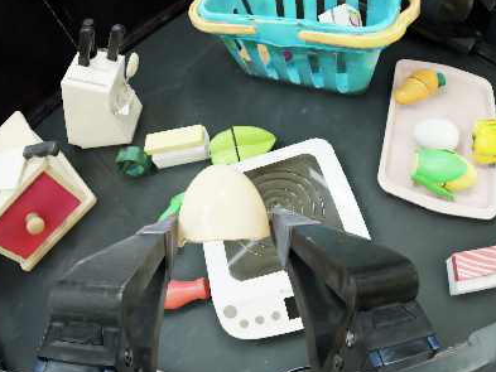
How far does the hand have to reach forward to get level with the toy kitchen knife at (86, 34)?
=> About 10.2 inches, forward only.
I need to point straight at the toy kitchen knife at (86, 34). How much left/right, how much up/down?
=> Shift it 5.9 inches to the left and 2.4 inches up.
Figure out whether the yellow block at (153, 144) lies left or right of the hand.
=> Should be left.
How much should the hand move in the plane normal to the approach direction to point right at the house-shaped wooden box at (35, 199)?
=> To line the gripper up with the house-shaped wooden box at (35, 199) in its own frame, it should move 8.5 inches to the left and 4.7 inches down.
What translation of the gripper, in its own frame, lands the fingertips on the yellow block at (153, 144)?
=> In gripper coordinates, the offset from the fingertips to the yellow block at (153, 144) is 2.9 inches to the left, 3.1 inches down and 9.7 inches forward.
